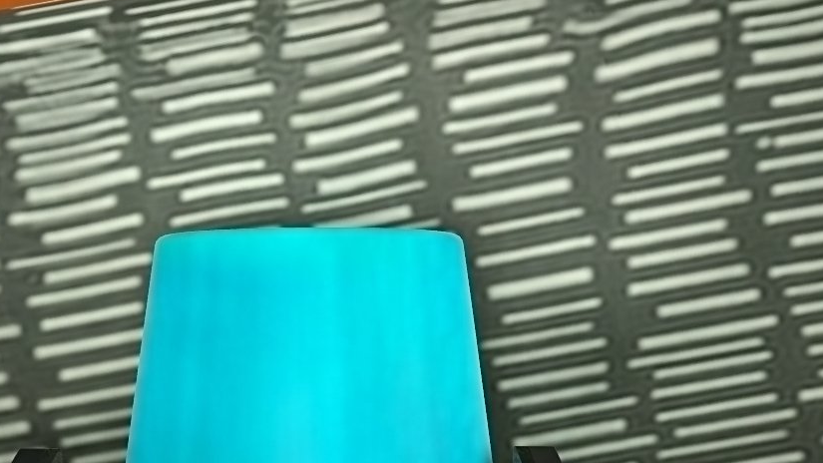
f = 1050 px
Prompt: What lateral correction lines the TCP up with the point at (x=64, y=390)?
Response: 2.1 in to the left.

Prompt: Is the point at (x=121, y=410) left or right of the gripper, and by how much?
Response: 1.6 in to the left.

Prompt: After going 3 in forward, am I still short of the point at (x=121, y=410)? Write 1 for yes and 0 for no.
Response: 0

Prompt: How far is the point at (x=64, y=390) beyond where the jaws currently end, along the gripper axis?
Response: 1.3 in.

